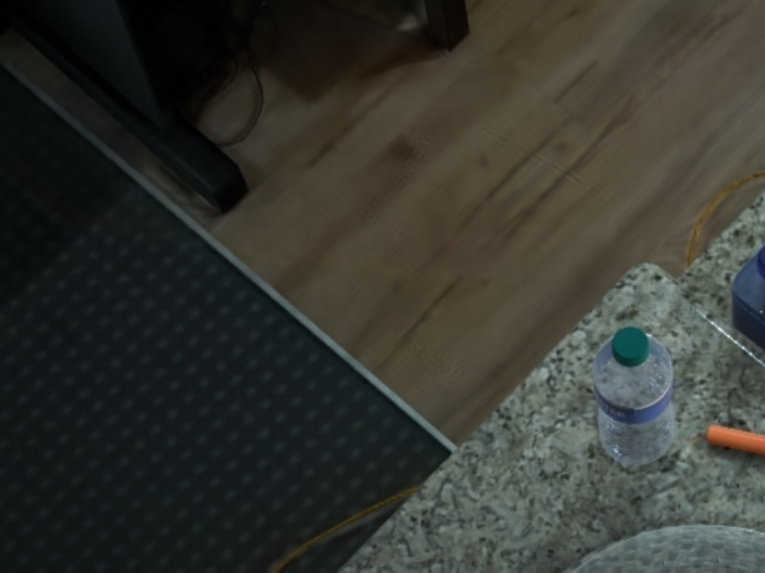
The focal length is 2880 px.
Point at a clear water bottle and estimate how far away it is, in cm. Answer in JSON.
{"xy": [640, 439], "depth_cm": 238.2}
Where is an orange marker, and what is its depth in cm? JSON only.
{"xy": [740, 439], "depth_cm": 242.8}
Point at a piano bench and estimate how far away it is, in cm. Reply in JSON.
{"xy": [444, 3], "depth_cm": 361.9}
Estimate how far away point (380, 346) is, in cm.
355.6
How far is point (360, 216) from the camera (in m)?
3.63
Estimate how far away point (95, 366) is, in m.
3.56
